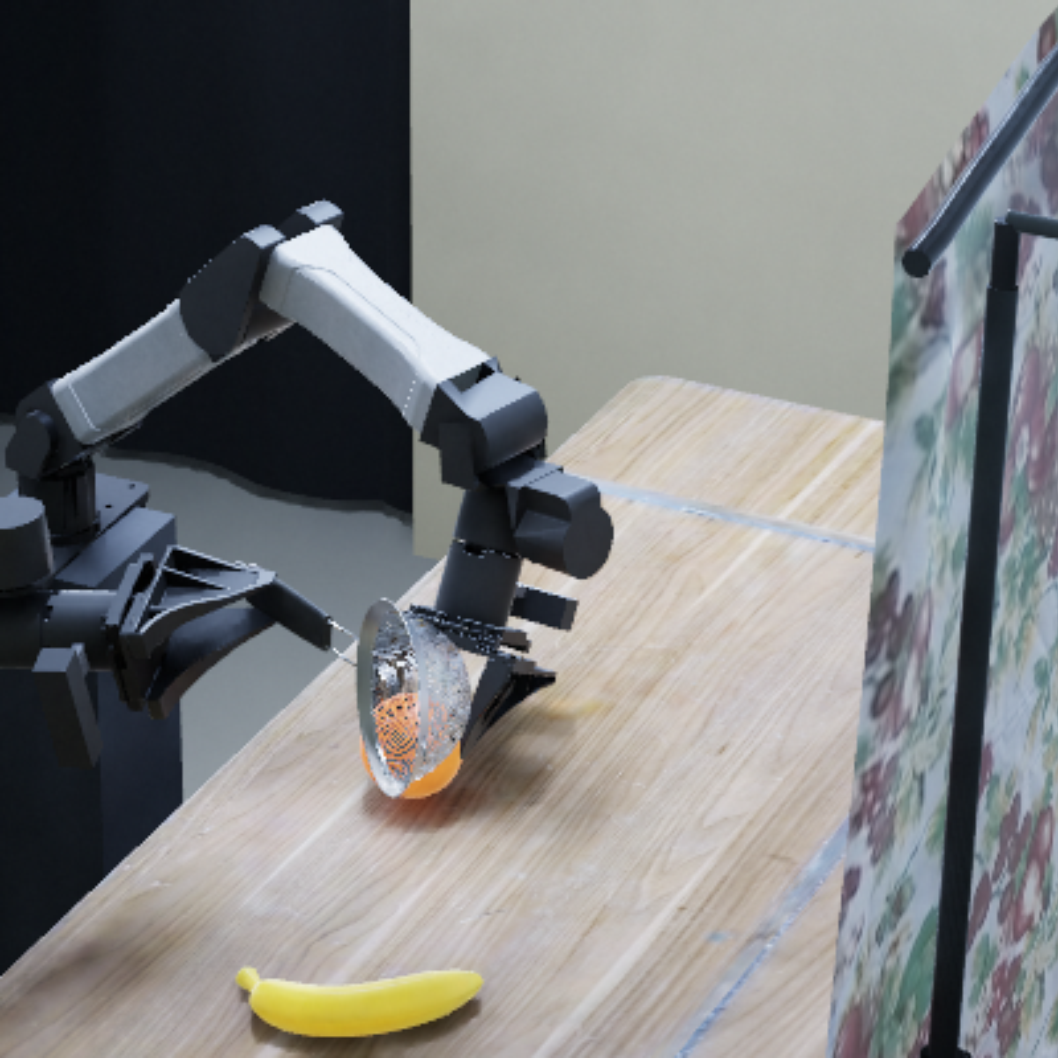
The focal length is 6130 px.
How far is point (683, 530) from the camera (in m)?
5.007
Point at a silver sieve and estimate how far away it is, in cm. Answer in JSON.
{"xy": [427, 760], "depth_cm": 424.0}
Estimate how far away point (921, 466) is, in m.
3.562
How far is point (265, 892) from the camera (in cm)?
447.4
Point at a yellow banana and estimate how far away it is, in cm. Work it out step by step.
Position in the image: (329, 1017)
Edge pixels: (248, 1002), (462, 1004)
Apparent span = sqrt((462 - 248)**2 + (1004 - 1002)**2) = 214 px
Physical span ~ 15.0 cm
Distance from the camera = focal length * physical span / apparent span = 6130 * 15.0 / 214 = 429.7 cm
